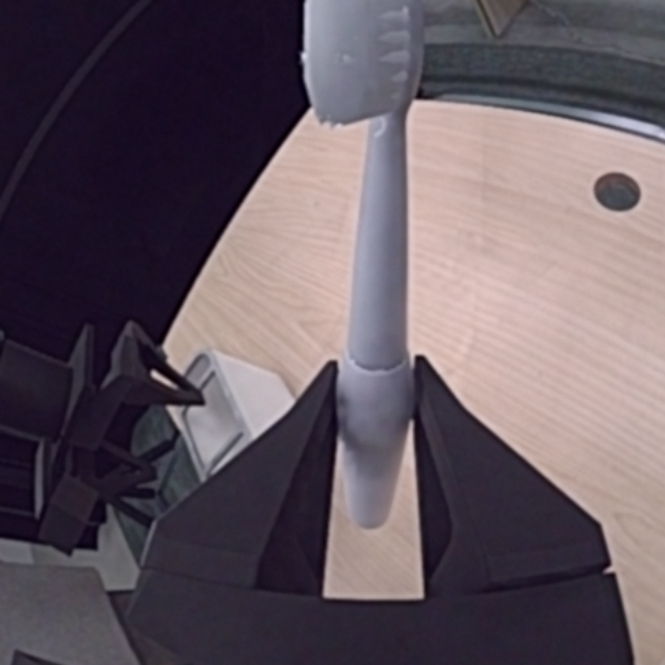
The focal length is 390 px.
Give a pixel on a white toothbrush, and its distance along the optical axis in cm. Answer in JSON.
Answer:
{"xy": [368, 45], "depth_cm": 3.7}

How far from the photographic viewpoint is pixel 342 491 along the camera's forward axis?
1.185 ft

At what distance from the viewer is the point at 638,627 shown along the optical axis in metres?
0.164

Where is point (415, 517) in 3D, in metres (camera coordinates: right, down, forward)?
(0.071, 0.165, 0.310)

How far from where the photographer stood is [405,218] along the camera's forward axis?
6.5 centimetres

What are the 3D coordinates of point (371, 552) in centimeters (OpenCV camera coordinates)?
(3.3, 20.7, 32.2)

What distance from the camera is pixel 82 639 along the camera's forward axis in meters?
0.225

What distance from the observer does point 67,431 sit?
201mm

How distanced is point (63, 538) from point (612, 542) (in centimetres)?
36.4

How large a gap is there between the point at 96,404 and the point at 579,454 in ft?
1.127

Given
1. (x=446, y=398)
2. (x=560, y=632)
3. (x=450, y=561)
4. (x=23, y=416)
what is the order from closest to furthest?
(x=560, y=632) < (x=450, y=561) < (x=446, y=398) < (x=23, y=416)

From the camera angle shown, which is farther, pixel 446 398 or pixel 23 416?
pixel 23 416

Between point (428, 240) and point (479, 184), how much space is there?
86 millimetres

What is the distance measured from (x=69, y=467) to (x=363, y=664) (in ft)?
1.006

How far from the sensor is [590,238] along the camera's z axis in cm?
28.7

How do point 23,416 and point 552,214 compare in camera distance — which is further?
point 552,214

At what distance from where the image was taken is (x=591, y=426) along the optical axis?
246 mm

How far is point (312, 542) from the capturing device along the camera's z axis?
3.62 inches
